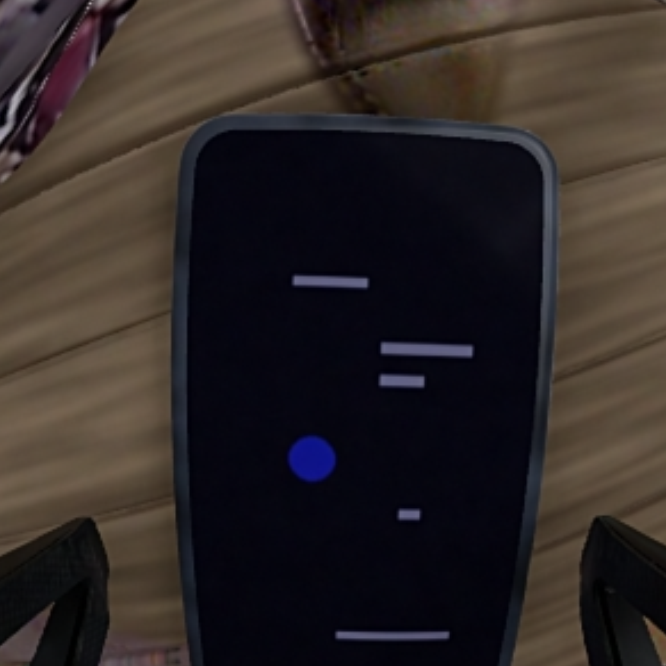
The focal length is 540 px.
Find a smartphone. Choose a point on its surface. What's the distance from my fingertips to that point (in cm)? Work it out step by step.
Where the fingertips would meet: at (338, 560), depth ≈ 9.3 cm
Smartphone: at (409, 336), depth ≈ 10.7 cm
Ahead = object depth - fingertip depth = 10.7 - 9.3 = 1.4 cm
Right of the fingertips ≈ 1.4 cm
Down from the fingertips ≈ -4.1 cm
Distance = sqrt(ahead^2 + right^2 + down^2) = sqrt(1.4^2 + 1.4^2 + (-4.1)^2) = 4.6 cm
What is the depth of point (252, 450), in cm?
10.8
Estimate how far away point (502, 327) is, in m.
0.107
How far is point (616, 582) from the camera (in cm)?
7.8
